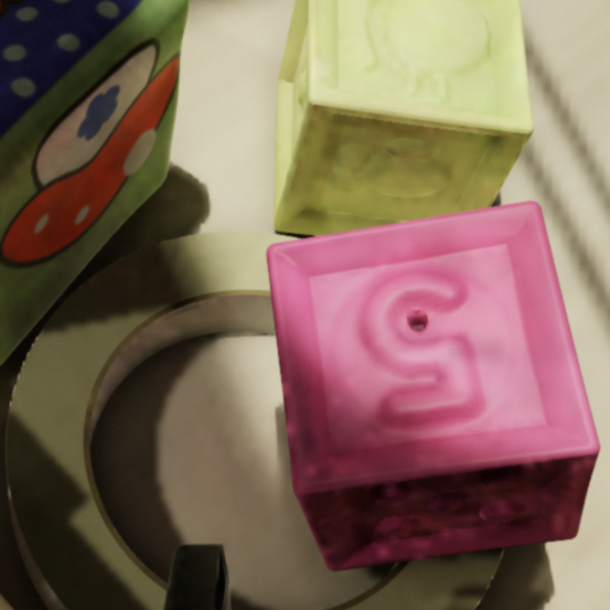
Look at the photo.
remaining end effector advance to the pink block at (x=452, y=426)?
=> approx. 3.1 centimeters
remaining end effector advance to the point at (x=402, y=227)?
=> approx. 5.6 centimeters
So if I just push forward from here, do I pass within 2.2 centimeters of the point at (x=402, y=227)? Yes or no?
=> no
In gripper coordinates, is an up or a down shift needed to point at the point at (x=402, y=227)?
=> up
